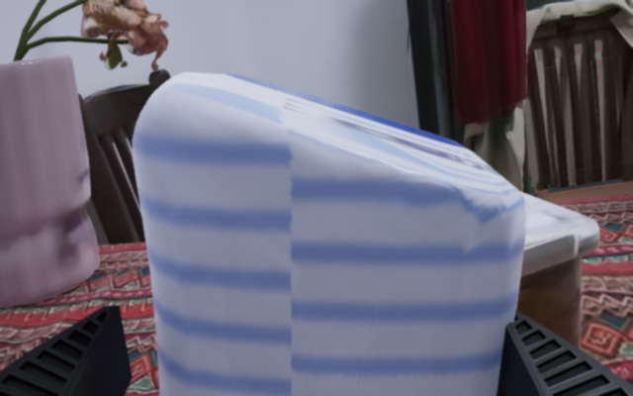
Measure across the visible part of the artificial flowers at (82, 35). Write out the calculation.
True size ≈ 16.4 cm
Edge pixels: (21, 35), (165, 35)
Size in pixels = 165 − 21 = 144 px
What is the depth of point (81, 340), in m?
0.149
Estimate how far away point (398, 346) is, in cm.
14.8
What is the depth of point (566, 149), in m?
1.553
